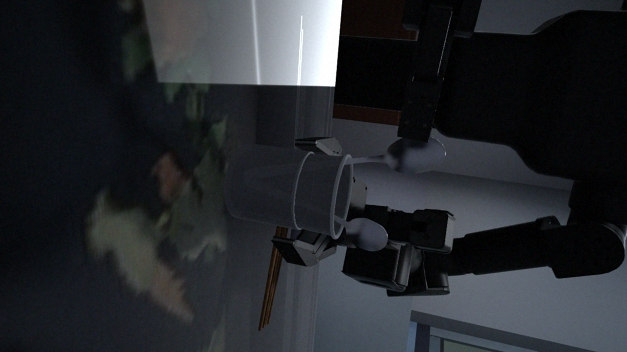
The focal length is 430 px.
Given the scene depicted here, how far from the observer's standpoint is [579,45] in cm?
61.0

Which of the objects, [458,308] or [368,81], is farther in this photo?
[458,308]

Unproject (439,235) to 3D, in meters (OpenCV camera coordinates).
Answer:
(0.138, 0.066, 0.466)

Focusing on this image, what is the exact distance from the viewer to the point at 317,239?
1.481ft

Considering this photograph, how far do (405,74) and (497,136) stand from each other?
10.55 inches

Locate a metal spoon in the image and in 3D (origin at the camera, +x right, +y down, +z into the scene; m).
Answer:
[404,157], at (0.082, -0.017, 0.383)

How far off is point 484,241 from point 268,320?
46.1 cm

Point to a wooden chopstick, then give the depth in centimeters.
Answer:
(271,267), 56.2 centimeters

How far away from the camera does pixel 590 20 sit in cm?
60.6

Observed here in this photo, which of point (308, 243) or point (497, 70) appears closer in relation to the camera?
point (308, 243)

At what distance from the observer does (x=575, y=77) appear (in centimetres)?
62.2

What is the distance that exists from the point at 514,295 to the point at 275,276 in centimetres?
140.2

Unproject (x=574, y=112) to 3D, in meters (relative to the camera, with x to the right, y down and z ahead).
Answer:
(0.390, -0.095, 0.634)

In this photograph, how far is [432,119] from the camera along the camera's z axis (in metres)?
0.339

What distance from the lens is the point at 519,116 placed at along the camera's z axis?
0.676 m

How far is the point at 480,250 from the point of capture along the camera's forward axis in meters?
0.817

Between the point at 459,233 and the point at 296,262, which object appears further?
the point at 459,233

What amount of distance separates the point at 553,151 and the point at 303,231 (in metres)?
0.436

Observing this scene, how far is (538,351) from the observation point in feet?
4.668
